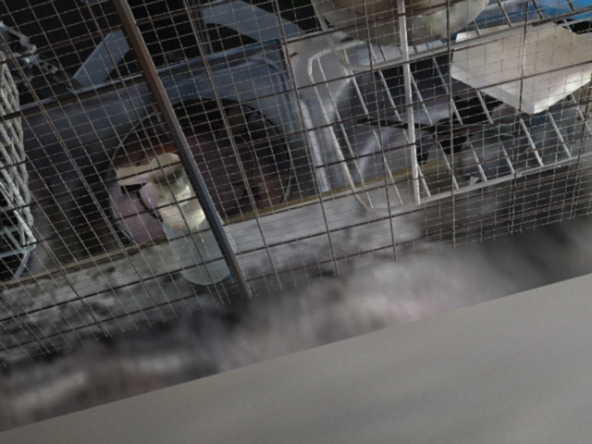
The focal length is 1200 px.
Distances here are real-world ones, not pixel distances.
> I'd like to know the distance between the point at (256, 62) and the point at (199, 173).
They're about 65.4 cm apart.
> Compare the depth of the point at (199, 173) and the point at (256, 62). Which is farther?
That's the point at (256, 62).
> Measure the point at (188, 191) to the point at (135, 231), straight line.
It comes to 41.8 cm.
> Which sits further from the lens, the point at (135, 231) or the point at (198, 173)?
The point at (135, 231) lies farther out.
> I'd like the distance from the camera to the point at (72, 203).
Estimated at 147.2 cm.
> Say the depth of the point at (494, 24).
I'd estimate 110.6 cm.
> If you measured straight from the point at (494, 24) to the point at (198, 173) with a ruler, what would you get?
Estimated: 35.7 cm.
